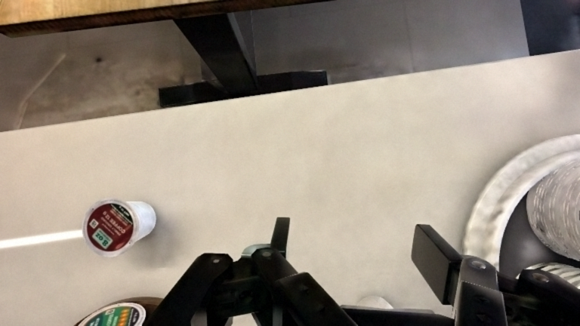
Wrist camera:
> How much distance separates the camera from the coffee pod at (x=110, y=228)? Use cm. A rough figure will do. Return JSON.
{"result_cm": 25}
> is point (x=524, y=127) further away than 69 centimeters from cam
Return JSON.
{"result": false}
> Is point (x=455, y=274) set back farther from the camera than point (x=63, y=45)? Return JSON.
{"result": false}
